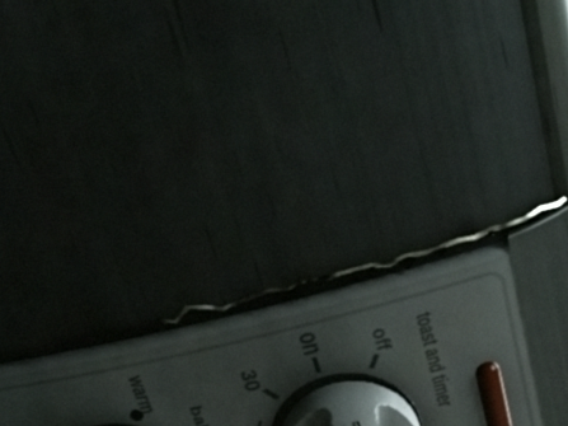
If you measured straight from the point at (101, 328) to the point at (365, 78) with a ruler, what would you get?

~0.086 metres

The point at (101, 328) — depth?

~0.206 metres

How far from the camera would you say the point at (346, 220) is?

~0.195 metres

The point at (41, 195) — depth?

~0.193 metres

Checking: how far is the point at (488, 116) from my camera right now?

~0.190 metres

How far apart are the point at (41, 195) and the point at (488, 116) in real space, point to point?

~0.102 metres

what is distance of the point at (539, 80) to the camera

~0.193 metres

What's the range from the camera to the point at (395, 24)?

~0.180 metres

